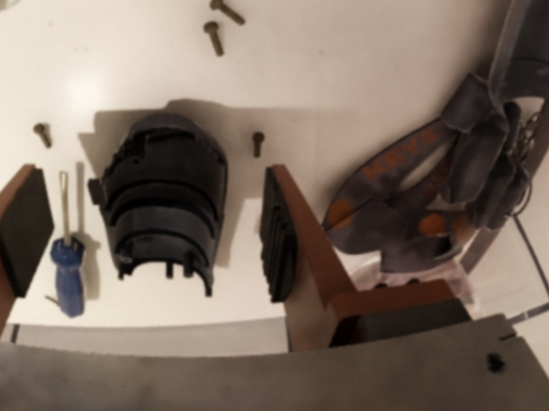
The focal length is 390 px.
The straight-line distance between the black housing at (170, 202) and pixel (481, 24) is 143 millimetres.
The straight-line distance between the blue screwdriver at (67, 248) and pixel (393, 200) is 157 millimetres.
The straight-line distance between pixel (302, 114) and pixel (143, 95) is 57 millimetres.
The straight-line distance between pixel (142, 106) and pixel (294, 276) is 77 millimetres.
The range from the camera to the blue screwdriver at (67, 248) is 168 millimetres.
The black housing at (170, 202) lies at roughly 164 millimetres from the camera.
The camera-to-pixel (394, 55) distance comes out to 126 millimetres.
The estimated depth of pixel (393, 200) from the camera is 186 millimetres.
